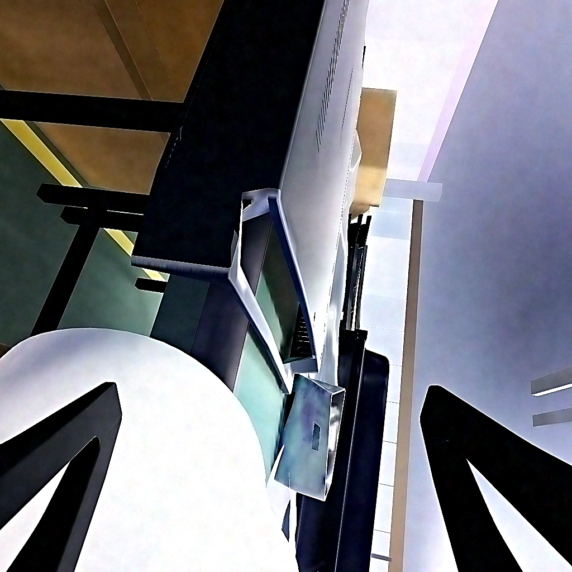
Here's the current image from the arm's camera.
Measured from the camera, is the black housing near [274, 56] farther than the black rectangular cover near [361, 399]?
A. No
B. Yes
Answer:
A
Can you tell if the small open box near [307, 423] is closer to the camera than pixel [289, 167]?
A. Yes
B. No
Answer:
B
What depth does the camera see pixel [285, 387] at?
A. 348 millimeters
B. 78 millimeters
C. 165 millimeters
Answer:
A
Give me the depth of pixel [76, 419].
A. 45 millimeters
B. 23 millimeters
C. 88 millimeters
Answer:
C
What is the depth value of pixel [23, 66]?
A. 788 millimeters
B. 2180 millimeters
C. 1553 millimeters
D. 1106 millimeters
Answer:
A
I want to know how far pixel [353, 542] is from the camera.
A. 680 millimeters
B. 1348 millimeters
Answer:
A
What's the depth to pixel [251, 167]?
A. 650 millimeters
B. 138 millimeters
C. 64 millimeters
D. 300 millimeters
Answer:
B
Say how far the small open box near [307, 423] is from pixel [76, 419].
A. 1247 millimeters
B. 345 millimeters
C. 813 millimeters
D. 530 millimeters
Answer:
B
